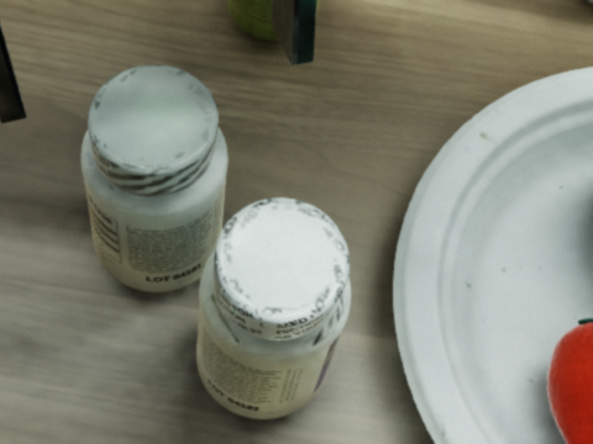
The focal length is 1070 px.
the spot at 500,51 depth estimate: 453mm
Euclidean the spot at 487,133–the spot at 101,111: 156mm
sensor-to-spot at 268,25 distance: 432mm
